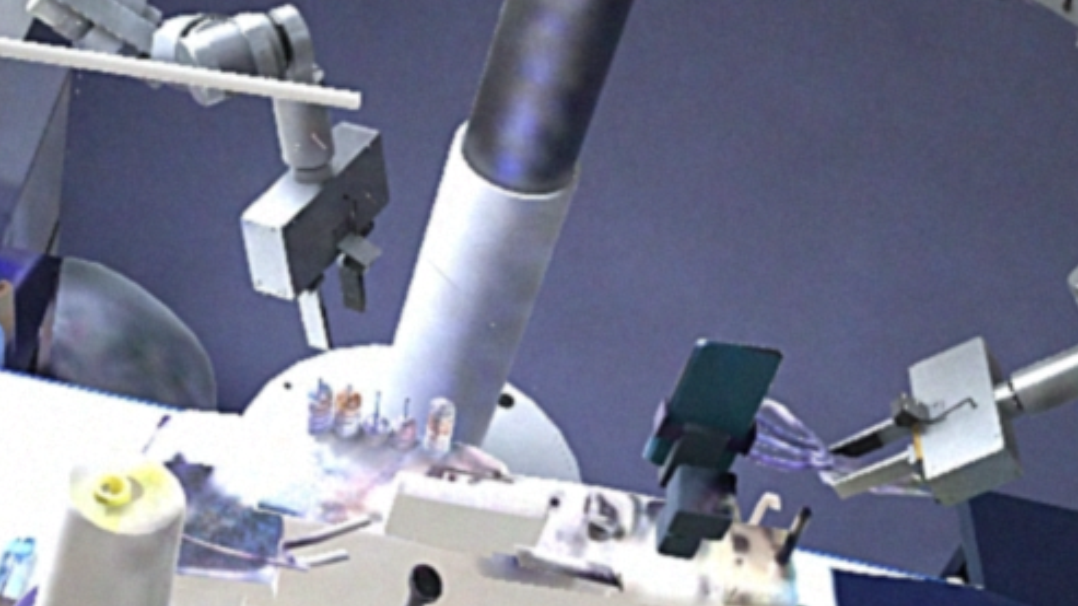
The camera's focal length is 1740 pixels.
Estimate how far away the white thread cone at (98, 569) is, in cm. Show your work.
Real size ≈ 8.8 cm
Edges: (43, 560), (174, 583)
Size in pixels = √((174 - 43)² + (583 - 560)²) = 133 px
Distance from the camera = focal length × real size / size in pixels = 1740 × 8.8 / 133 = 115.1 cm
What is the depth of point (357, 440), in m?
1.541
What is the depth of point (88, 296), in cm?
240.4
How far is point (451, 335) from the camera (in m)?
2.203
